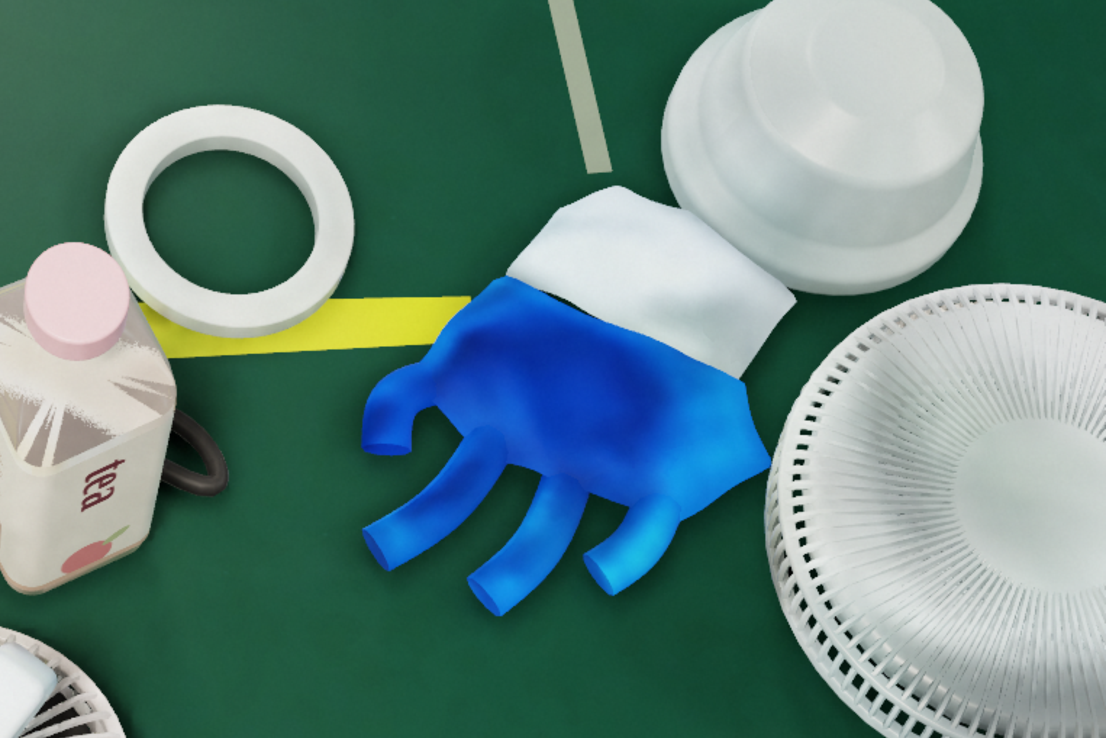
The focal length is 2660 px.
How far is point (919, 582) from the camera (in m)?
1.107
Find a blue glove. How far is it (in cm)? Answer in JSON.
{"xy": [597, 428], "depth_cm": 115.7}
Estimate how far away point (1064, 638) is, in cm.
110.9
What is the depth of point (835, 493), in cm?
111.7
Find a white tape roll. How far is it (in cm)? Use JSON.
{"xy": [255, 315], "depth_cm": 115.5}
